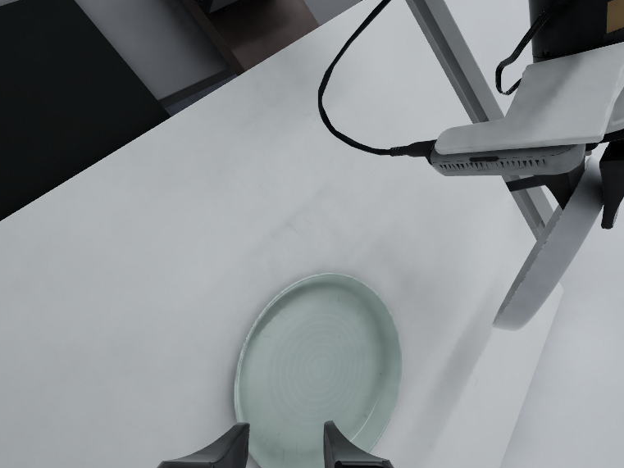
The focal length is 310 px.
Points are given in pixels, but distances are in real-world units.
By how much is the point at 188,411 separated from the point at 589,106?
32.5 centimetres

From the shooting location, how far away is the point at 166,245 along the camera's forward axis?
246mm

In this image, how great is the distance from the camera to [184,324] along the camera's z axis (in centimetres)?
24.8

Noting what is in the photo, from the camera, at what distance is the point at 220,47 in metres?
0.322

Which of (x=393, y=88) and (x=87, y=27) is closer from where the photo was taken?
(x=87, y=27)

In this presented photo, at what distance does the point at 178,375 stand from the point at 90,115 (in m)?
0.230

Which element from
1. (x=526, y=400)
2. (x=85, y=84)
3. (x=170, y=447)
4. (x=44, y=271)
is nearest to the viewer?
(x=44, y=271)

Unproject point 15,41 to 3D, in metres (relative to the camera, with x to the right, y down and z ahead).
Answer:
(-0.234, -0.152, 0.237)

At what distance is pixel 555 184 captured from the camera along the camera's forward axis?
243mm

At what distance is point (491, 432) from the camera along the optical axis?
1.449ft

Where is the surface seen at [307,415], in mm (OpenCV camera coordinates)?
(-5, 172, 292)

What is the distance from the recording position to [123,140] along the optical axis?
0.269m

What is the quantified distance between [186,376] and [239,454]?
0.376 feet

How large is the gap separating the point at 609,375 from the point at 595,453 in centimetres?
11.4

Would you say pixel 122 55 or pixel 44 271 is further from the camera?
pixel 122 55

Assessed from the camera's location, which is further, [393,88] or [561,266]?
[393,88]

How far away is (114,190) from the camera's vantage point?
23.1 centimetres

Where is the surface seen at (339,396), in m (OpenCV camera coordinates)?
(0.026, 0.163, 0.312)

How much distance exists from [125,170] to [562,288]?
72.6 cm

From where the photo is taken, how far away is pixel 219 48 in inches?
12.81

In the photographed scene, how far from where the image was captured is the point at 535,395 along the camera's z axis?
49.0 centimetres

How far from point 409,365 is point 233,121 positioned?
0.334m

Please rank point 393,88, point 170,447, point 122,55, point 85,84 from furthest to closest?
point 393,88
point 122,55
point 85,84
point 170,447
